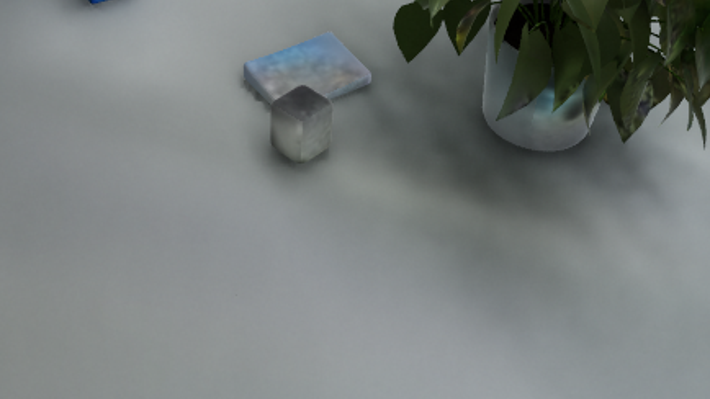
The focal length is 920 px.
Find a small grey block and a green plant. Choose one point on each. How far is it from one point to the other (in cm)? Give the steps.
Small grey block: at (311, 136), depth ≈ 92.4 cm
Green plant: at (561, 69), depth ≈ 85.9 cm
Gap in the image plane ≈ 25.2 cm
Depth gap = 92.4 − 85.9 = 6.5 cm
Straight-line distance = √(gap in the image plane² + depth gap²) = √(25.2² + 6.5²) = 26.0 cm
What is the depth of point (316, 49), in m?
1.065
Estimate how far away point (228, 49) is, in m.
1.077
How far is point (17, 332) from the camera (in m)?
0.749
